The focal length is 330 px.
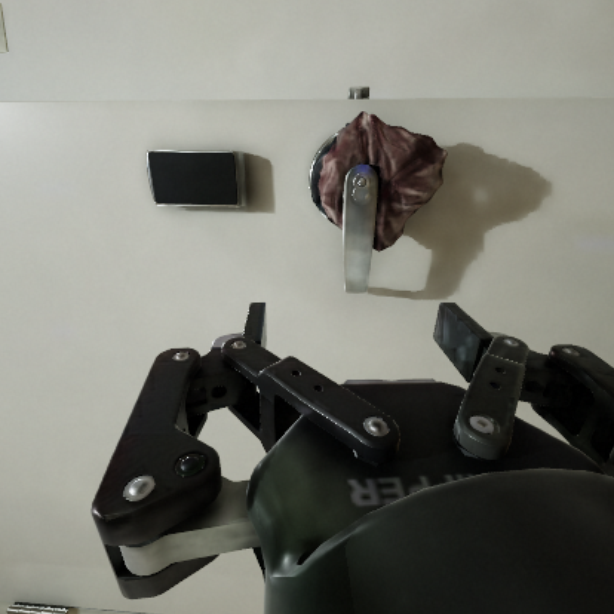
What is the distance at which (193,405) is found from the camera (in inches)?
4.33

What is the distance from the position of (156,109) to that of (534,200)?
38.1 cm

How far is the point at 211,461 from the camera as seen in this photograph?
0.230 feet

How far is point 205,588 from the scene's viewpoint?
0.624 meters

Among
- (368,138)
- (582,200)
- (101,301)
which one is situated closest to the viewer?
(368,138)

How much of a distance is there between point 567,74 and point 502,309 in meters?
0.347

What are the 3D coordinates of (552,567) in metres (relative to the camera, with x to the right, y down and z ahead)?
(0.024, 0.026, 0.032)

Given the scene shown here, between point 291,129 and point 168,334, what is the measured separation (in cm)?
27.9

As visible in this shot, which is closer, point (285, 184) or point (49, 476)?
point (285, 184)

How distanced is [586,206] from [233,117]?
35.6 cm

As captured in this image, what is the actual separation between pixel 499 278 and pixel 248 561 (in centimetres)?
61.8

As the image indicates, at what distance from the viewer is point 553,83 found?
1.421 ft

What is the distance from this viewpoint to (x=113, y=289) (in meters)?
0.393

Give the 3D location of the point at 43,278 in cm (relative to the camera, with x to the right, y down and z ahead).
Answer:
(-31.6, -3.5, 39.4)

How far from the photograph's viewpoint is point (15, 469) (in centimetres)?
53.3

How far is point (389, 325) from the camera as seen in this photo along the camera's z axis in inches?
15.08

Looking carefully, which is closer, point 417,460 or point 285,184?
point 417,460

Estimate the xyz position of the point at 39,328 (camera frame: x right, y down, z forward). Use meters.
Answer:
(-0.345, 0.028, 0.423)

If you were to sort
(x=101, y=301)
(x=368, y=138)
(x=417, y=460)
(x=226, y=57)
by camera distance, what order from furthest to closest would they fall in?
(x=226, y=57)
(x=101, y=301)
(x=368, y=138)
(x=417, y=460)

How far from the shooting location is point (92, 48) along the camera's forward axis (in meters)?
0.472

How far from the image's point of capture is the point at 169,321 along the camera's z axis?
40.4 centimetres

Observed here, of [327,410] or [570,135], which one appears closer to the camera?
[327,410]

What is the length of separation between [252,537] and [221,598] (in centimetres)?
77.4
